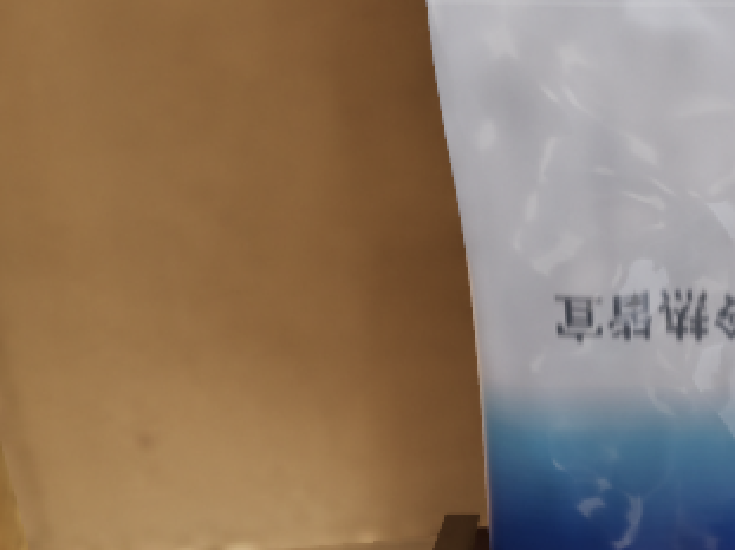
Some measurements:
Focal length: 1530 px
1. How far is the spot at pixel (485, 69) from me, looking through this camera?
A) 781 mm
B) 138 mm
C) 246 mm
D) 439 mm
B
2. Checking: how far is the spot at pixel (1, 22) from my camera right now?
A) 44 mm
B) 191 mm
C) 91 mm
B
3. Tell me how far into the scene the spot at pixel (296, 378) sits, measured from the camera.
A) 138 mm
B) 203 mm
B
4. Tell me the distance from the camera to the spot at pixel (667, 525).
A) 259 mm
B) 83 mm
C) 47 mm
D) 147 mm
D
